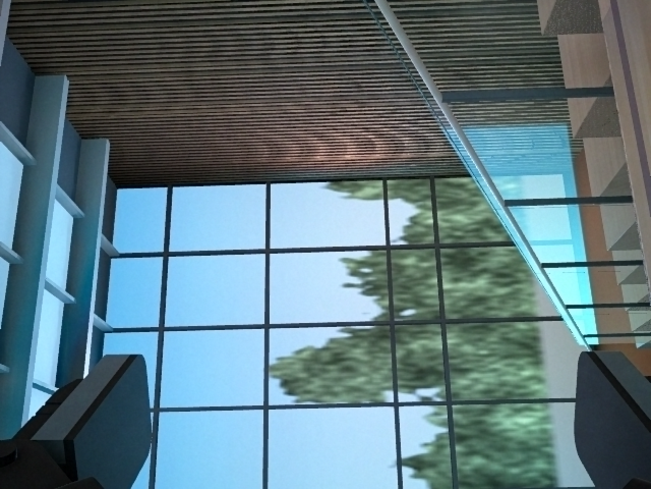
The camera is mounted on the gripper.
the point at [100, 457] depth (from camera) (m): 0.12
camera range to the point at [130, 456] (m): 0.14
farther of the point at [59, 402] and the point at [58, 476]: point at [59, 402]
